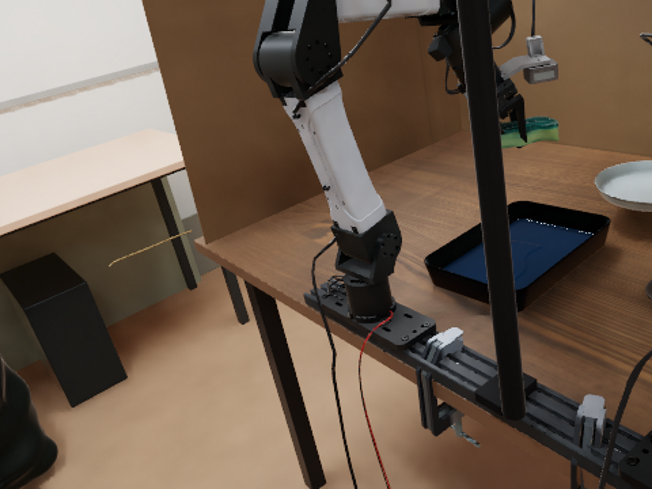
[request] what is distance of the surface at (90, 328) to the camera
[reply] Approximately 2.17 m.
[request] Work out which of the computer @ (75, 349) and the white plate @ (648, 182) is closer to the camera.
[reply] The white plate is closest.
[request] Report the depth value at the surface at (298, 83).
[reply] Maybe 0.68 m.
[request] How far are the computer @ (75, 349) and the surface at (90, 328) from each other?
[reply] ~0.09 m
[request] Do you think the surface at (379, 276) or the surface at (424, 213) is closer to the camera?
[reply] The surface at (379, 276).
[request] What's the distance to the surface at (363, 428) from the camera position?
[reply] About 1.80 m from the camera.
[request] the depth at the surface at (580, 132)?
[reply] About 1.36 m.
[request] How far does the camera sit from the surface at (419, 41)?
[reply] Looks like 1.50 m.
